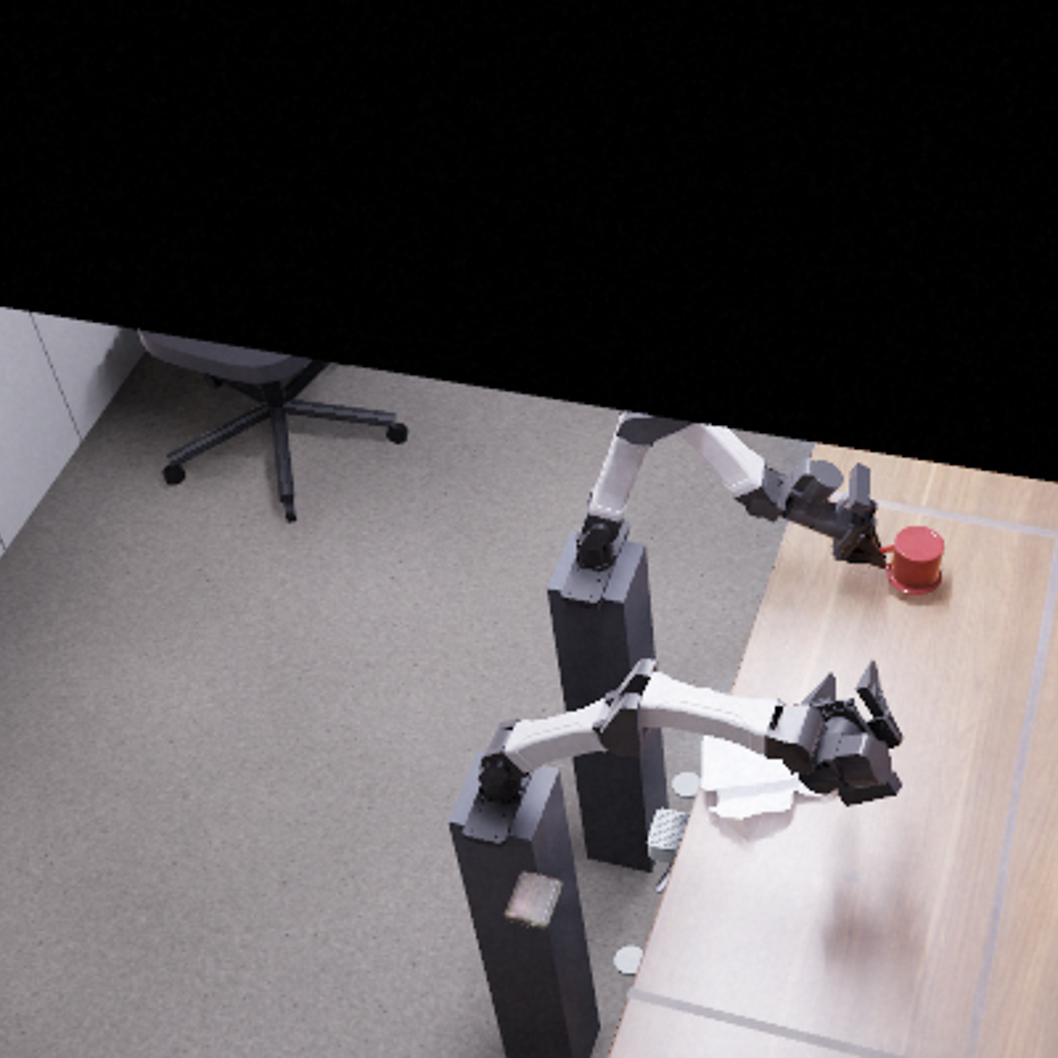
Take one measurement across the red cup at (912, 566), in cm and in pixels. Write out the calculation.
Actual size ≈ 11.4 cm
Edges: (912, 527), (912, 595)
Size in pixels = 595 - 527 = 68 px
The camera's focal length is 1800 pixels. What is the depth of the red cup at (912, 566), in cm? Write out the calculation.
Distance from the camera = focal length × actual size / size in pixels = 1800 × 11.4 / 68 = 301.8 cm
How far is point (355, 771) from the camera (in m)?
3.989
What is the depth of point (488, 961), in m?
3.139
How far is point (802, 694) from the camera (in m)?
2.922
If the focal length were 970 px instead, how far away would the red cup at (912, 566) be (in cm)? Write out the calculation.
Distance from the camera = focal length × actual size / size in pixels = 970 × 11.4 / 68 = 162.6 cm
